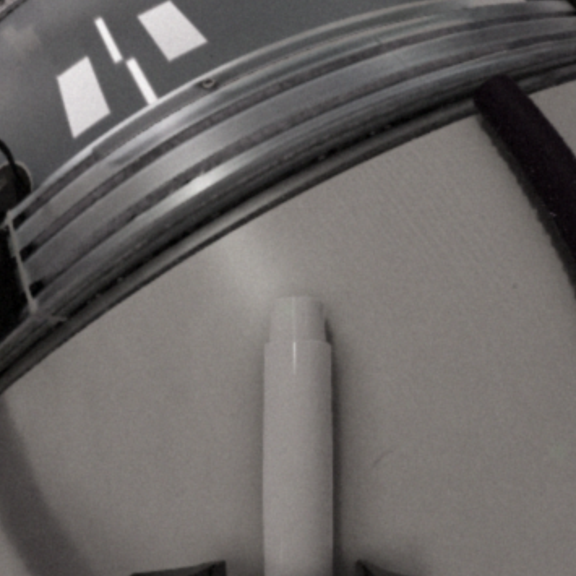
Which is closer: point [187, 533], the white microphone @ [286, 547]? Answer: The white microphone @ [286, 547].
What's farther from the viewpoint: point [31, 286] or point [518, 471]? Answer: Point [31, 286].
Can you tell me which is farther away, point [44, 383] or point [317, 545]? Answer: Point [44, 383].
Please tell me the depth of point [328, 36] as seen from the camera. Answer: 216 mm.
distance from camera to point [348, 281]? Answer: 190 mm.
